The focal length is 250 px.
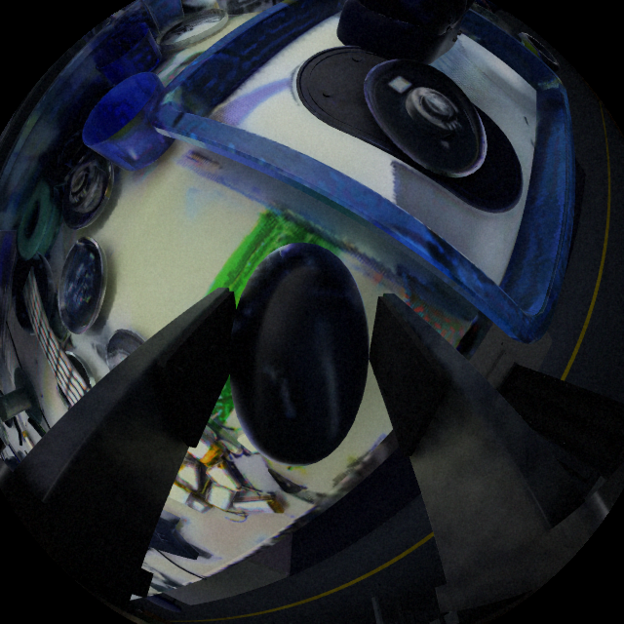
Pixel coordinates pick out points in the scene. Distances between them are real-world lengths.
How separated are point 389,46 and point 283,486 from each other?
1.082ft

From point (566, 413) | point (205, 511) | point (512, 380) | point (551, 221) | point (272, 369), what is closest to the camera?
point (272, 369)

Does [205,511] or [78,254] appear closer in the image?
[78,254]

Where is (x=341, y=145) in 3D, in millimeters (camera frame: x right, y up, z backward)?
(17, 96, -120)

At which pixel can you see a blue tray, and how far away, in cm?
(422, 216), 12.3 cm

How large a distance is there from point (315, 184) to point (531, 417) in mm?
717

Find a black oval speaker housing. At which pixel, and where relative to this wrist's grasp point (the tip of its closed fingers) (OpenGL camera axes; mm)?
[423,130], offset (70, 115, -28)

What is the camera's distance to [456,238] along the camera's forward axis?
12.4 centimetres

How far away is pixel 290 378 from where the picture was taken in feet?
0.209

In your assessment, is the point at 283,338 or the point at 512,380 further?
the point at 512,380

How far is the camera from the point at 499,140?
0.387ft

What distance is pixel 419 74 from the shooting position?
0.102 meters

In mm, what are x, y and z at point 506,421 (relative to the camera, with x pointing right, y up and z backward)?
(27, -15, -24)

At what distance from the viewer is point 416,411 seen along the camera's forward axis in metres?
0.042

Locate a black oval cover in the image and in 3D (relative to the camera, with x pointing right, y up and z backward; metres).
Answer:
(301, 328), at (-0.003, -0.004, -0.065)

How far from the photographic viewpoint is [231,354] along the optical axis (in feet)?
0.235

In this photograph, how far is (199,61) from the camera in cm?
8.2

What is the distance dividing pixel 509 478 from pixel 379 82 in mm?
192

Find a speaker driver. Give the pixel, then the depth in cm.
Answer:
(89,181), 11.8 cm

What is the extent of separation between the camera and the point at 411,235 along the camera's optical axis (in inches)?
3.58

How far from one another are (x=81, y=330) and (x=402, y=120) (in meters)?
0.270
